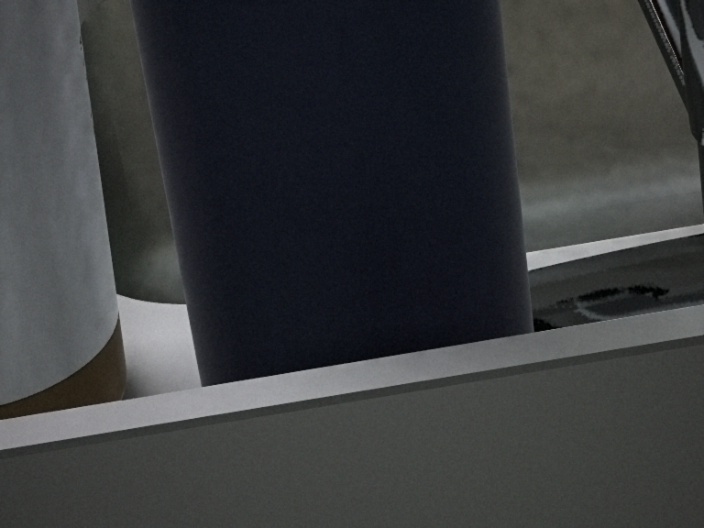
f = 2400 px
- Which of these is closer to the viewer: pixel (148, 342) or pixel (269, 197)?
- pixel (269, 197)
- distance from camera to pixel (619, 96)?
- about 958 millimetres
- Tell me the distance from the viewpoint to pixel (644, 317).
- about 444 millimetres
